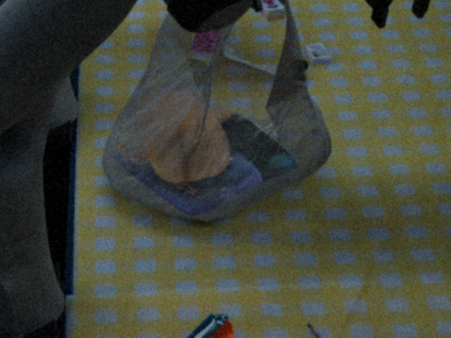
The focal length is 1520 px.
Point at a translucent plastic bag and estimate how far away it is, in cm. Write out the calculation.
Pixel: (249, 131)
Edge pixels: (106, 141), (306, 82)
Size in the image = √((306 − 106)² + (141 − 82)²) = 209 px
Actual size ≈ 31.1 cm
Depth = focal length × actual size / size in the image = 1520 × 31.1 / 209 = 226.2 cm
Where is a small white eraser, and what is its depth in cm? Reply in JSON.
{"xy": [316, 50], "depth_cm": 258.1}
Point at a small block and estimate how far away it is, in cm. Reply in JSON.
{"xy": [270, 14], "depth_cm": 242.9}
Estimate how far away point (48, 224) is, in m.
2.46
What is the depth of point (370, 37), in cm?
263.8
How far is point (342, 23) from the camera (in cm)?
268.9
